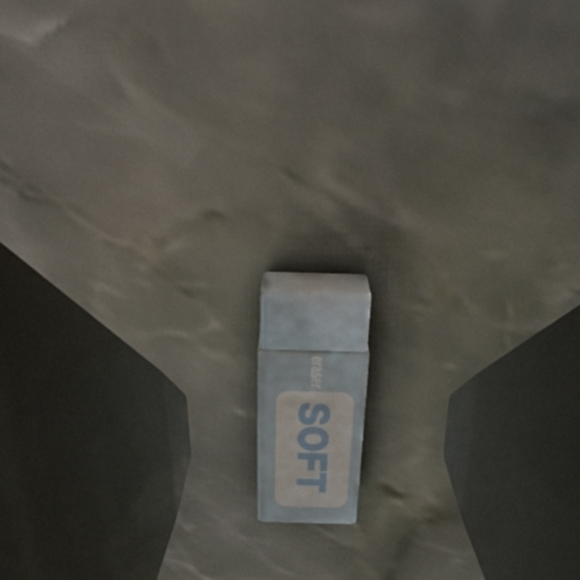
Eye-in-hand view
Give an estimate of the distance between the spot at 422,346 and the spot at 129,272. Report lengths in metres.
0.056 meters
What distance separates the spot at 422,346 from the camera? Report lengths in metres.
0.129 meters
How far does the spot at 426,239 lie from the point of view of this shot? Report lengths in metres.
0.120 meters
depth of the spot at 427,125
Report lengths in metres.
0.112 meters
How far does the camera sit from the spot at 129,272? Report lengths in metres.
0.124 meters
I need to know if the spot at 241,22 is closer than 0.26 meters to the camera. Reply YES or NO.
YES
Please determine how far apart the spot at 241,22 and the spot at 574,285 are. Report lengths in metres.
0.074 meters
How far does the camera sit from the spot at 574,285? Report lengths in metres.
0.123 meters
